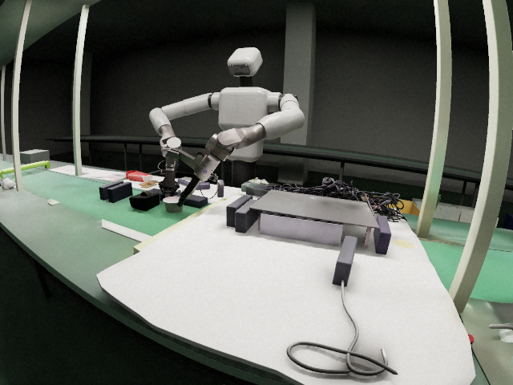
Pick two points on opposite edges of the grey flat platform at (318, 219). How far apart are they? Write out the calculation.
Real span ≈ 33.1 cm
Edge pixels: (259, 211), (379, 228)
Span in pixels = √((379 − 259)² + (228 − 211)²) = 121 px
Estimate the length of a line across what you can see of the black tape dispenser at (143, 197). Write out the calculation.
Real span ≈ 8.0 cm
Edge pixels: (141, 191), (149, 210)
Span in pixels = √((149 − 141)² + (210 − 191)²) = 21 px
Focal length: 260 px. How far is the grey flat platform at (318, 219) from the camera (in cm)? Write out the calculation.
Distance from the camera = focal length × real span / span in pixels = 260 × 33.1 / 121 = 71.1 cm
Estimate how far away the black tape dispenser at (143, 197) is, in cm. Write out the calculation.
Distance from the camera = focal length × real span / span in pixels = 260 × 8.0 / 21 = 99.0 cm
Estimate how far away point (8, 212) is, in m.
0.797
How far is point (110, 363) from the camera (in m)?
0.942
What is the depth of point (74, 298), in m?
1.102
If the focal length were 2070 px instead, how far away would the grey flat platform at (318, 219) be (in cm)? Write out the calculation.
Distance from the camera = focal length × real span / span in pixels = 2070 × 33.1 / 121 = 566.3 cm
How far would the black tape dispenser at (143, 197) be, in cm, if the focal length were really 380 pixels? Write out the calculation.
Distance from the camera = focal length × real span / span in pixels = 380 × 8.0 / 21 = 144.8 cm
